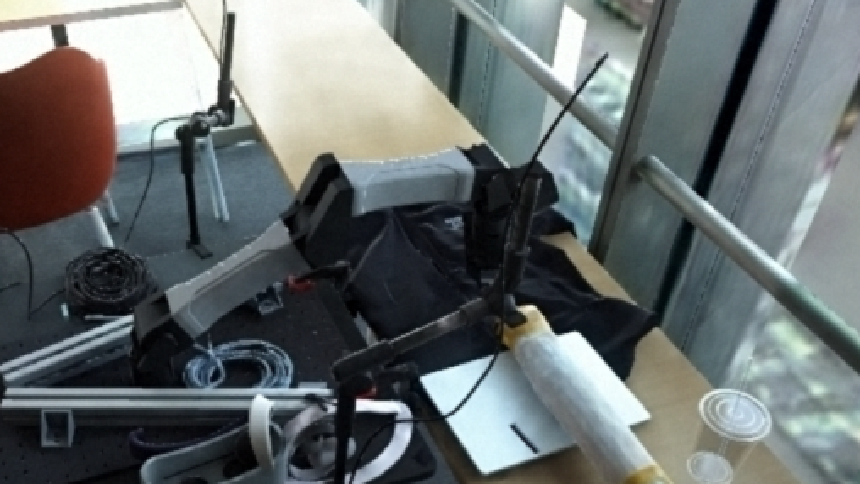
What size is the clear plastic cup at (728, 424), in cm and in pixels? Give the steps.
True size ≈ 14.1 cm
Edge pixels: (689, 471), (752, 396)
Size in pixels = √((752 − 689)² + (471 − 396)²) = 98 px
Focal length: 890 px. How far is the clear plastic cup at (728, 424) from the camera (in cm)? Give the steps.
Depth = focal length × true size / size in pixels = 890 × 14.1 / 98 = 128.1 cm
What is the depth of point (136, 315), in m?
1.246
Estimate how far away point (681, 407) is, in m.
1.384
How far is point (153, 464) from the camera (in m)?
1.127
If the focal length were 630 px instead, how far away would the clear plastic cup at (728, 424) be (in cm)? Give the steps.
Depth = focal length × true size / size in pixels = 630 × 14.1 / 98 = 90.6 cm
